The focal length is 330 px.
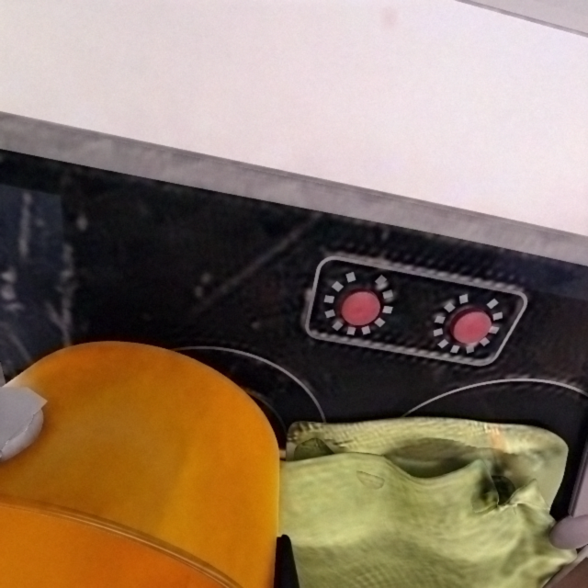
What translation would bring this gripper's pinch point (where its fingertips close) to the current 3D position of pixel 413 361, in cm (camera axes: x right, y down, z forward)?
(4.6, -3.9, 3.5)

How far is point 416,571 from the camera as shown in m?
0.155

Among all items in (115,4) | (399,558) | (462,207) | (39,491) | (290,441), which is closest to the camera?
(39,491)

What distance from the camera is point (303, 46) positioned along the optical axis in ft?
0.250

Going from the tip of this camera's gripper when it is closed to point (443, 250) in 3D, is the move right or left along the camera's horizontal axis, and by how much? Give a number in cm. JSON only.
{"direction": "right", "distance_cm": 4.8}

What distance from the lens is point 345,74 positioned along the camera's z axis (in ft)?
0.259

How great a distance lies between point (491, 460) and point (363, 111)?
0.138 meters

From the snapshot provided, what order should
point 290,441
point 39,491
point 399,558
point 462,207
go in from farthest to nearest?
point 399,558
point 290,441
point 462,207
point 39,491

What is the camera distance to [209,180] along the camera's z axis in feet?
0.278

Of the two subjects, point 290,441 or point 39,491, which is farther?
point 290,441

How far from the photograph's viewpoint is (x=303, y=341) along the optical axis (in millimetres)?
108

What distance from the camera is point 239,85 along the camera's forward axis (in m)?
0.080

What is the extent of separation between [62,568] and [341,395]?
100mm

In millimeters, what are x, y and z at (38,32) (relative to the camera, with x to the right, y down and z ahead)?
(-59, -60, 74)

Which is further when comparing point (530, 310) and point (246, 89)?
point (530, 310)

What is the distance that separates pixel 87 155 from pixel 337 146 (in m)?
0.064

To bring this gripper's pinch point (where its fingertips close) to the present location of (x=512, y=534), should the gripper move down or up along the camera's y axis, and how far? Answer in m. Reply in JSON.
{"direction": "down", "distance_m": 0.037}

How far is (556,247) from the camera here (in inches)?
3.71

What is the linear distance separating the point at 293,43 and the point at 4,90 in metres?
0.071

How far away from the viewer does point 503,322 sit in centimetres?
10.5

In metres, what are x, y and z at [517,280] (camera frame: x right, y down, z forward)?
(0.068, -0.004, 0.099)

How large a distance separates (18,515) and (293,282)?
106 mm

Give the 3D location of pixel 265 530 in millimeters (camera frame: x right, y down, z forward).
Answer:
(-6, 49, 67)

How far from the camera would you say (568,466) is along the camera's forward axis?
137mm

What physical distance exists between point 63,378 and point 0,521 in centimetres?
6.3

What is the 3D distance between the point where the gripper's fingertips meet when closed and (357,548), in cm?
8.1
